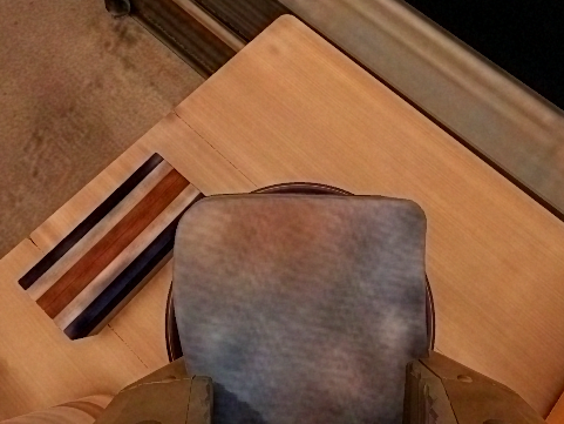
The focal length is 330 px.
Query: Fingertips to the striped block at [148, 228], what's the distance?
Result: approx 0.168m
